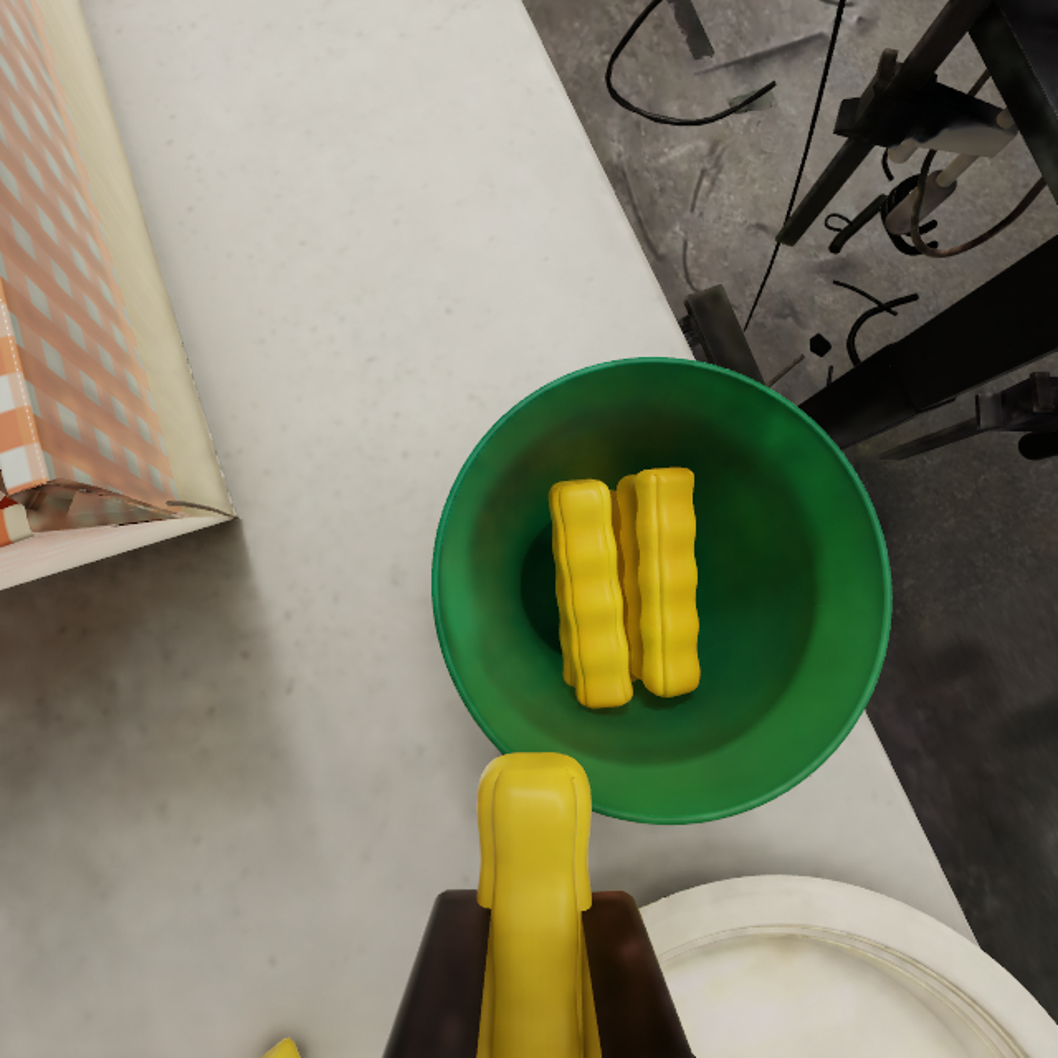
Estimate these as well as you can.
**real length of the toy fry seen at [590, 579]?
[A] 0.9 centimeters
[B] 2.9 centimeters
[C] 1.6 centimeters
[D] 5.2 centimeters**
D

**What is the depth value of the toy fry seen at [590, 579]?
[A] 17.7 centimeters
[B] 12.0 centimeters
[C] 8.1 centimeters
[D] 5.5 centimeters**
B

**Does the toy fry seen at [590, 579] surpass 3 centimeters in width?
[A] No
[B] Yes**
A

